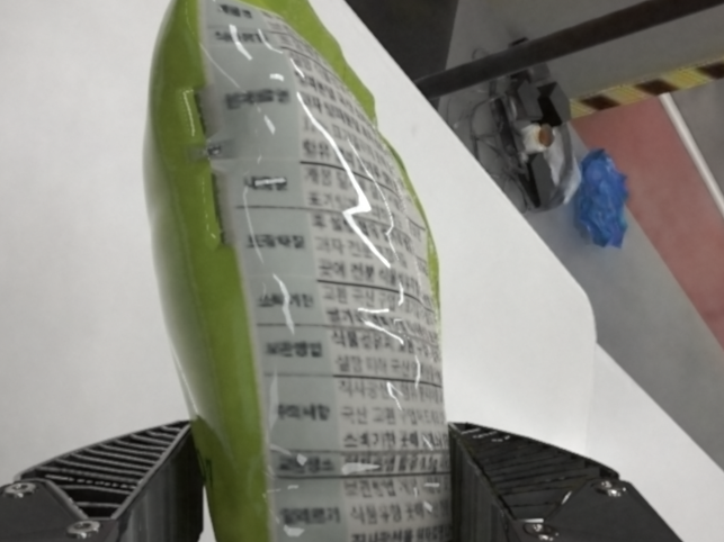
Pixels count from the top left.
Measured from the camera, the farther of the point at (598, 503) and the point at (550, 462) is the point at (550, 462).
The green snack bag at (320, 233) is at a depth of 14.9 centimeters.
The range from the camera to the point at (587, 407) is 77.7 centimeters.
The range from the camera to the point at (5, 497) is 13.8 centimeters.
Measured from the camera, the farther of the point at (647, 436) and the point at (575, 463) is the point at (647, 436).
